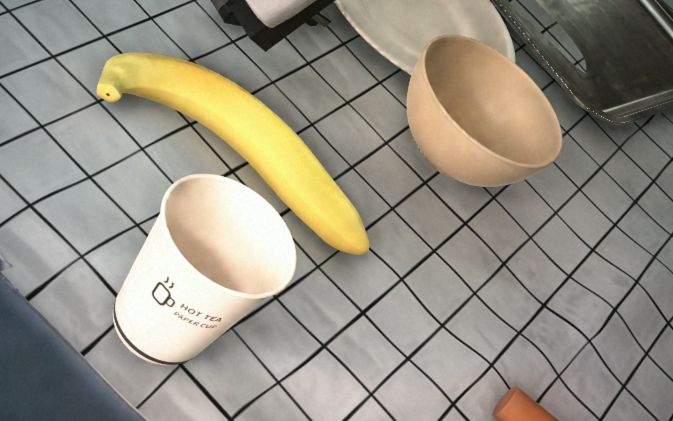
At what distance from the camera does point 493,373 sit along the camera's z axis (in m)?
0.821

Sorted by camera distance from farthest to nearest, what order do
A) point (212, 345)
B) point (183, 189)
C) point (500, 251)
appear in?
point (500, 251), point (212, 345), point (183, 189)

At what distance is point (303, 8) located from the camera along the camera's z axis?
30.20 inches

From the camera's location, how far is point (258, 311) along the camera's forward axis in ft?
2.453

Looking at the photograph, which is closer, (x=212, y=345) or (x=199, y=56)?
(x=212, y=345)

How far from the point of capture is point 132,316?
66.9 centimetres

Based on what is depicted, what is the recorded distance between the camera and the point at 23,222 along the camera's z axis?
0.694 m

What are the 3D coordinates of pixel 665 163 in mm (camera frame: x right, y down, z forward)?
(276, -39, 1120)

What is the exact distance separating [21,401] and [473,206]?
39.9cm

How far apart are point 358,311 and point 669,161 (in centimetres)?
43.5

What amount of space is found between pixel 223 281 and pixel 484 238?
10.37 inches

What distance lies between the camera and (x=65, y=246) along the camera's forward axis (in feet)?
2.283

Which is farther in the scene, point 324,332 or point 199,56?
point 199,56

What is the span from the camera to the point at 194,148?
803mm

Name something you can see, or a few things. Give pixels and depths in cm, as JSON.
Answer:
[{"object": "beige bowl", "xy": [450, 92], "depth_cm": 96.9}, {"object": "yellow banana", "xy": [224, 106], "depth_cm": 80.5}, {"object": "silver tray", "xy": [632, 54], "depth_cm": 120.9}, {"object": "white paper cup", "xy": [199, 297], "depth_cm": 63.5}]

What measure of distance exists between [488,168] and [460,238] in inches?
2.02

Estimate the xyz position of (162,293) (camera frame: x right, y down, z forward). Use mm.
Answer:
(-84, 40, 645)

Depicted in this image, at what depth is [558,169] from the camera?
1.021 m
